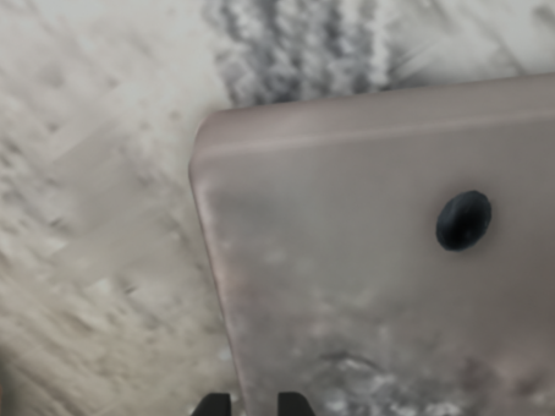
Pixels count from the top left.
Prompt: depth of the black oval gem at pixel (451, 226)
In m, please. Just the number.
Response: 0.129

Prompt: In this photo, does the spot at pixel (531, 236) lie less than 0.08 metres from the point the shot was taken from? Reply YES or NO.
Response: NO.

Prompt: need distance the spot at pixel (224, 164) to the black oval gem at pixel (451, 226)
In m, please. Just the number.
Response: 0.031

Prompt: How far off is the spot at pixel (224, 164) from whoever took this picture? In m, please. Just the number.
Response: 0.128

